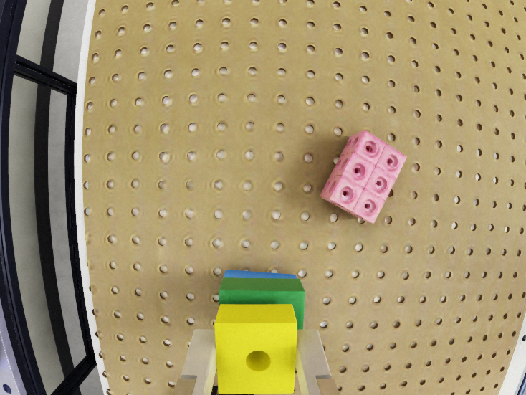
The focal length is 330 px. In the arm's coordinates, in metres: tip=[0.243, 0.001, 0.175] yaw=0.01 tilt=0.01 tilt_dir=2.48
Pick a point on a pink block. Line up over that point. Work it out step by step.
Pink block: pixel (377, 161)
Spot straight below the gripper: (256, 298)
Error right in the picture ~ 0.091 m
Error up in the picture ~ 0.121 m
Picture right, in the arm's axes = (cos(yaw), sin(yaw)) = (cos(0.01), sin(0.01)) = (1.000, 0.010)
Picture up, in the arm's axes = (-sin(yaw), cos(yaw)) = (-0.010, 1.000)
Move = error right * picture right + error up * picture up = 0.091 * (1.000, 0.010) + 0.121 * (-0.010, 1.000) = (0.090, 0.122) m
Target = tip + move = (0.243, 0.001) + (0.090, 0.122) = (0.333, 0.123) m
Length of the move = sqrt(0.090**2 + 0.122**2) = 0.152 m
Lined up to begin with (within 0.02 m)? 0.152 >= 0.02, so no
